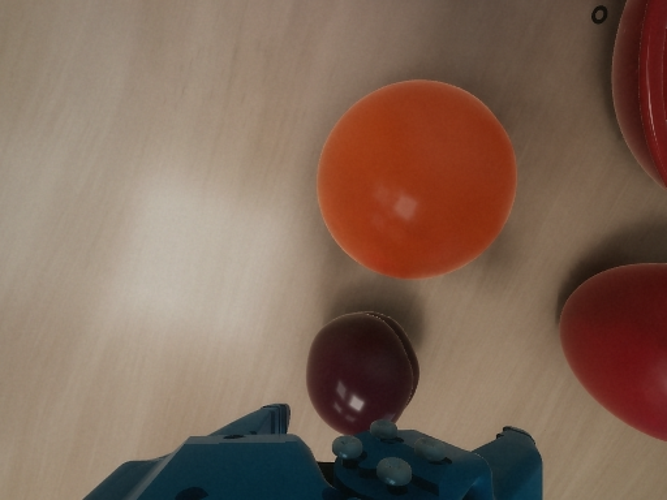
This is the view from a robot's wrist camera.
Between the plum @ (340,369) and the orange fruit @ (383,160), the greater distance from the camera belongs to the plum.
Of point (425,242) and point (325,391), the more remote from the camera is point (325,391).
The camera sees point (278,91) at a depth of 16 centimeters.
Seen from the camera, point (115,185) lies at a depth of 17 centimeters.
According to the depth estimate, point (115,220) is 17 centimeters from the camera.
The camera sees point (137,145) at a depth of 17 centimeters.
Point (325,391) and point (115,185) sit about 13 centimeters from each other.
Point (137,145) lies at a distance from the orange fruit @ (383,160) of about 12 centimeters.
